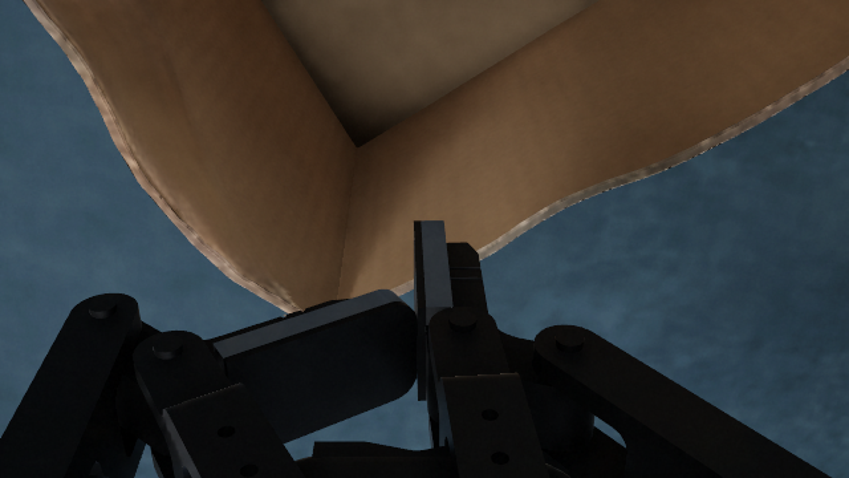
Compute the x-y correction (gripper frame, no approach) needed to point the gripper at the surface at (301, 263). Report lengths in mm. Left by 40 mm / down by 53 mm.
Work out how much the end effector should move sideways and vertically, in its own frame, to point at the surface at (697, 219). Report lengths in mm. Right by 134 mm / down by 105 mm.
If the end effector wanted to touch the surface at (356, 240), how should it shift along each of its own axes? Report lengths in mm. Left by 24 mm / down by 60 mm / forward by 120 mm.
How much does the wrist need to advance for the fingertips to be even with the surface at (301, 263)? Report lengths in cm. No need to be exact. Roughly 9 cm.
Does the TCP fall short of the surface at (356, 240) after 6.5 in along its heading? No.
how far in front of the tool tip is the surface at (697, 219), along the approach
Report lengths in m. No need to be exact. Roughly 0.22 m.
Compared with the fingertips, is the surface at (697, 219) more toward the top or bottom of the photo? Top.
